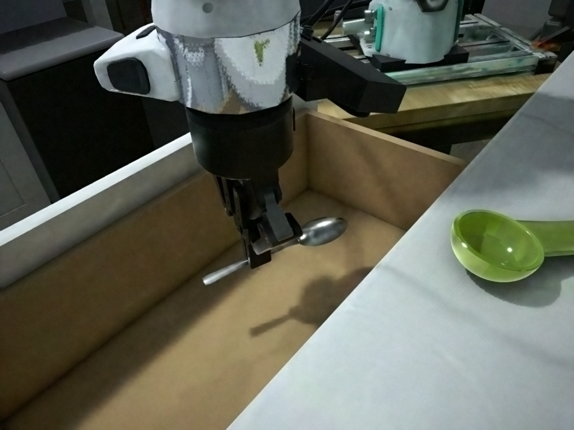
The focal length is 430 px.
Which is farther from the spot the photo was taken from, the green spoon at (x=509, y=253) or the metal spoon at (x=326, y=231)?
The metal spoon
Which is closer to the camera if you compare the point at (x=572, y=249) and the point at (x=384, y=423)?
The point at (x=384, y=423)
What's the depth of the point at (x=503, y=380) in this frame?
6.6 inches
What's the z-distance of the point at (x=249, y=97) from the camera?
10.0 inches
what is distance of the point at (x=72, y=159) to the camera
57.2 inches
